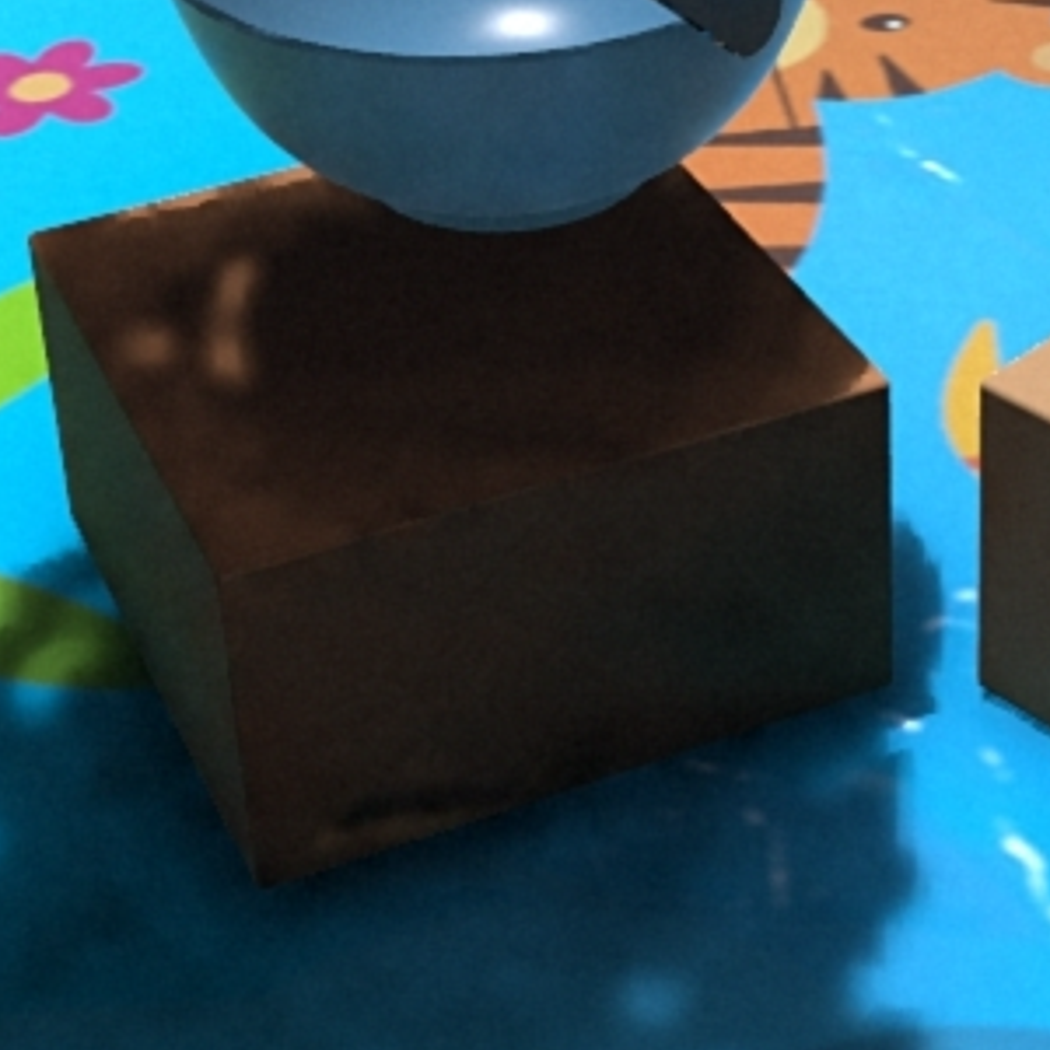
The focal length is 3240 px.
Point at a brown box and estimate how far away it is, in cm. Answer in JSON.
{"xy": [649, 484], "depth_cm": 36.8}
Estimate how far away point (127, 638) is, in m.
0.41
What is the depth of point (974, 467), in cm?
43.8
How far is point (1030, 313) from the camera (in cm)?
47.2
